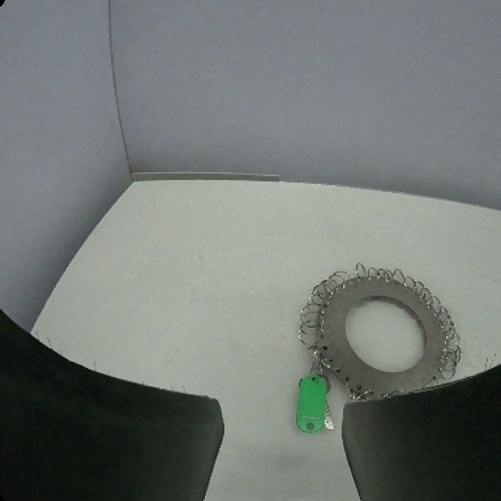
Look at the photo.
The straight-line distance between the gripper tips and the grey round keyring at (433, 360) is 201 millimeters.
From the viewpoint of this photo, the spot at (346, 302) is 246 millimeters away.
The off-center distance of the spot at (440, 358) from the gripper centerline is 150 millimeters right.
Along the camera's viewing axis, the spot at (431, 360) is 200 millimeters out.
